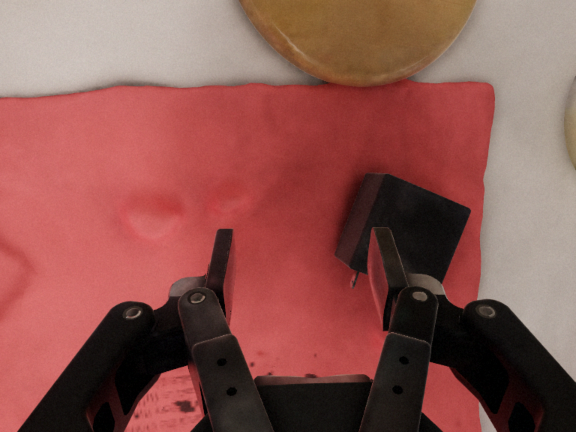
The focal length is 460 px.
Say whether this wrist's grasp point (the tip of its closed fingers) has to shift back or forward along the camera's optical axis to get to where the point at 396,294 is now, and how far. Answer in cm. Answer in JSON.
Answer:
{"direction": "back", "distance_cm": 3.9}

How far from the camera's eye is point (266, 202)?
0.271m

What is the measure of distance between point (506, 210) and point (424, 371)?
0.249m

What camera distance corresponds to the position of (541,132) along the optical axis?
0.324 metres

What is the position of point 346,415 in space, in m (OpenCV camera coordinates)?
(0.014, 0.047, 0.108)

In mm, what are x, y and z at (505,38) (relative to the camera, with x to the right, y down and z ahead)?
(147, -120, 308)

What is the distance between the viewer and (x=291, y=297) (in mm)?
281

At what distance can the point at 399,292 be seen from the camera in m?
0.148

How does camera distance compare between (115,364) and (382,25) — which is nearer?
(115,364)

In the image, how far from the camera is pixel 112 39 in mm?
243

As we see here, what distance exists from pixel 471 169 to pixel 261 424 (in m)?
0.257

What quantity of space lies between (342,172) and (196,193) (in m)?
0.090

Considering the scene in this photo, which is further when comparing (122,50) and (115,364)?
(122,50)

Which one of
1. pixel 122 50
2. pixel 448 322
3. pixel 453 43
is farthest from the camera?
pixel 453 43

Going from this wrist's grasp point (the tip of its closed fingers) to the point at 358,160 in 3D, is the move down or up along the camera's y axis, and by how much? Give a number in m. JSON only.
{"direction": "up", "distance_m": 0.045}

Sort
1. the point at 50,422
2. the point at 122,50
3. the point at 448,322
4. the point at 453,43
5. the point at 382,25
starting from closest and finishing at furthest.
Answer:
1. the point at 50,422
2. the point at 448,322
3. the point at 122,50
4. the point at 382,25
5. the point at 453,43

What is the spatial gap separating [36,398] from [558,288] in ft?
1.174

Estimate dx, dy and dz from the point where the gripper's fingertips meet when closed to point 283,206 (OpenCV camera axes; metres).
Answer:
(-0.010, -0.017, 0.088)

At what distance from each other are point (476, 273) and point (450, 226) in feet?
0.251

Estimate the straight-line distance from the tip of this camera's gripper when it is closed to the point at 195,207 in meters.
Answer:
0.094

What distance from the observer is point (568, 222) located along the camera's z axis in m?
0.340

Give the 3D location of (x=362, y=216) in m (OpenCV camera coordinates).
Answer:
(0.043, 0.000, 0.260)

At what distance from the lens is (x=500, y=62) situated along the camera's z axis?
1.013 ft

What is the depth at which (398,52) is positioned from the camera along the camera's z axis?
274mm

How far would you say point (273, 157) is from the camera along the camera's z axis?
26.4 cm

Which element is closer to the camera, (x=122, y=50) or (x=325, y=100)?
(x=122, y=50)

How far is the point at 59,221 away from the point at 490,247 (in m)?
0.278
